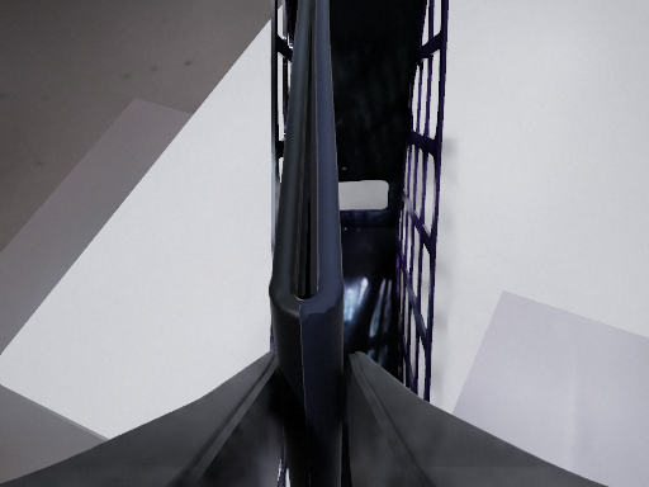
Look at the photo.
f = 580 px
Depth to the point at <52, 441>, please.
115.4 cm
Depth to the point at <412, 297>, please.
32.1 cm
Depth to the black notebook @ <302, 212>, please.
10.5 cm
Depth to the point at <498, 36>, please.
61.9 cm
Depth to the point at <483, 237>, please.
47.5 cm
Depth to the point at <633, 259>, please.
45.7 cm
